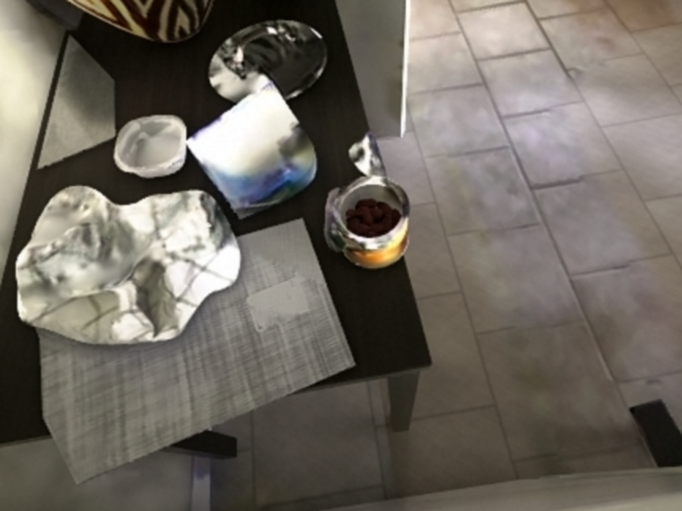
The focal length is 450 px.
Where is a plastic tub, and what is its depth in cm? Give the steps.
Position in the image: (146, 141)
Opposite edges: (115, 146), (185, 146)
Span in pixels = 185 - 115 = 70 px
Actual span ≈ 9.6 cm
Distance from the camera = focal length · actual span / span in pixels = 450 · 9.6 / 70 = 61.7 cm
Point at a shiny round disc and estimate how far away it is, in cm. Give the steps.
Position in the image: (234, 67)
Opposite edges: (211, 62), (326, 59)
Span in pixels = √((326 - 211)² + (62 - 59)²) = 115 px
Actual span ≈ 18.0 cm
Distance from the camera = focal length · actual span / span in pixels = 450 · 18.0 / 115 = 70.4 cm
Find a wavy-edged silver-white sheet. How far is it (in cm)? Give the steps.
Position in the image: (73, 264)
Opposite edges: (124, 345), (130, 205)
Span in pixels = √((130 - 124)² + (345 - 205)²) = 140 px
Actual span ≈ 16.7 cm
Distance from the camera = focal length · actual span / span in pixels = 450 · 16.7 / 140 = 53.7 cm
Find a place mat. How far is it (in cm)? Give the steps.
Position in the image: (253, 322)
Opposite edges: (42, 410), (326, 288)
Span in pixels = √((326 - 42)² + (410 - 288)²) = 309 px
Actual span ≈ 31.5 cm
Distance from the camera = focal length · actual span / span in pixels = 450 · 31.5 / 309 = 45.9 cm
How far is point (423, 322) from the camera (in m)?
1.26
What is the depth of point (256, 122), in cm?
59.9
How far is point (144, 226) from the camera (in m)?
0.53
